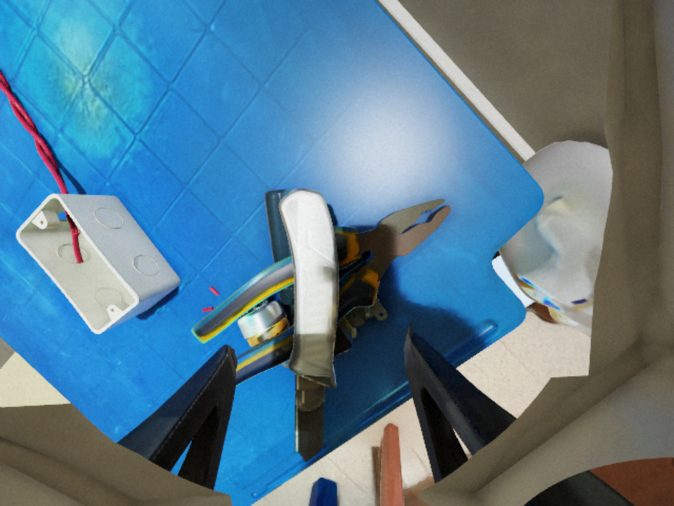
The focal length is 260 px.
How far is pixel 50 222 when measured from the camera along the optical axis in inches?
7.78

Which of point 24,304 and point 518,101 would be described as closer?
point 24,304

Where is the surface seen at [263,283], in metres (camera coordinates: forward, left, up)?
(0.177, 0.050, -0.021)

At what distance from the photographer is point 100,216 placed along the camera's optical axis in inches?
8.19

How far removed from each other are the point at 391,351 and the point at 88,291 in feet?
0.864

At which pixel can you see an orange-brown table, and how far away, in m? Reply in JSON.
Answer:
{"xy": [389, 445], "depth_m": 0.736}

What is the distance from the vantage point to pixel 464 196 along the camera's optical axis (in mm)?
190

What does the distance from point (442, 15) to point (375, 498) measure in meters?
1.316

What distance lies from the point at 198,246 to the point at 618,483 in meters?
1.279

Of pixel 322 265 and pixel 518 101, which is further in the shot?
pixel 518 101

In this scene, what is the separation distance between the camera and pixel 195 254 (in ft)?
0.763

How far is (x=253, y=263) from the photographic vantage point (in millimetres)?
226

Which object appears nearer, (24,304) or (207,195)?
(207,195)

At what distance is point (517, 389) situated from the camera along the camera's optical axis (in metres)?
0.732

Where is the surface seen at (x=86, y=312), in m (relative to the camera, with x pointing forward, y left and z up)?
(0.211, 0.204, -0.049)

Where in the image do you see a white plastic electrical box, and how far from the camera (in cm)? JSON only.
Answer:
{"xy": [130, 283], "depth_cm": 19.7}

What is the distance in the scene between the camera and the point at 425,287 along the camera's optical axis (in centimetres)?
20.7

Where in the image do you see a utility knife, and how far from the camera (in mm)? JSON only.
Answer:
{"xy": [323, 295], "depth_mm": 163}

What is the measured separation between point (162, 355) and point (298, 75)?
28.6 cm

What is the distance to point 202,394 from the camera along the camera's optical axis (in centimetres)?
7.4

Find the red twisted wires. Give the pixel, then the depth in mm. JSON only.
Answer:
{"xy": [59, 178], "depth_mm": 219}
